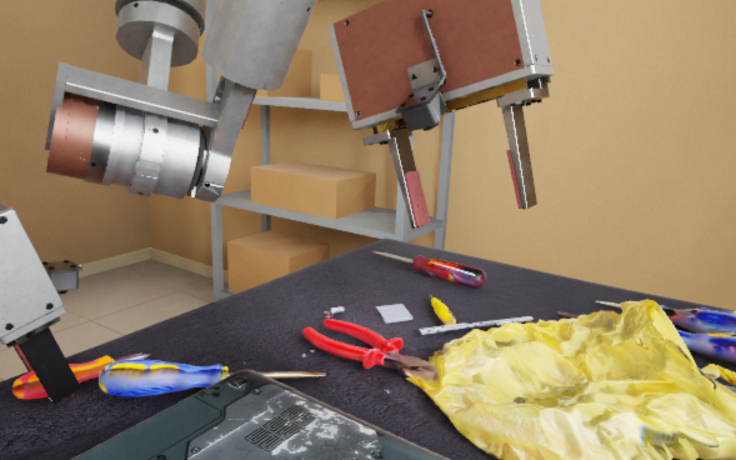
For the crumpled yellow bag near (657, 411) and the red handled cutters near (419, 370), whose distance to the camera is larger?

the red handled cutters

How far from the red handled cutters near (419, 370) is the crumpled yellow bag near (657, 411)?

199 millimeters

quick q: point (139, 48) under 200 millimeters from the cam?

no

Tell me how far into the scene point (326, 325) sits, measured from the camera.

629 millimeters

